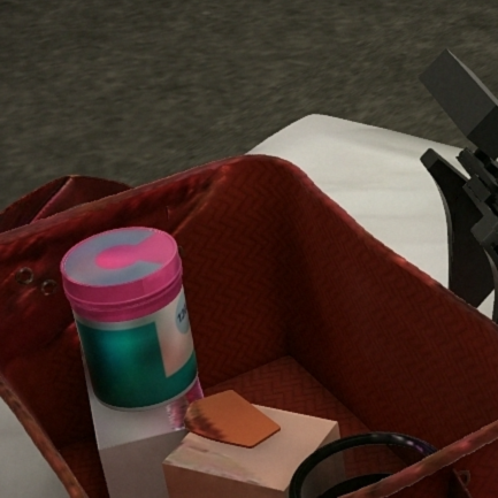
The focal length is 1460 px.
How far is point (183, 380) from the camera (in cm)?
91.4
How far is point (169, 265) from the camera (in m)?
0.88
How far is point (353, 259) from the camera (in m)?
0.92
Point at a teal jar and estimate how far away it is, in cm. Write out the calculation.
Location: (146, 343)
Endpoints: (84, 355), (190, 333)
Apparent span = √((190 − 84)² + (355 − 333)²) = 108 px
True span ≈ 6.7 cm
Depth = focal length × true span ÷ apparent span = 1460 × 6.7 ÷ 108 = 90.6 cm
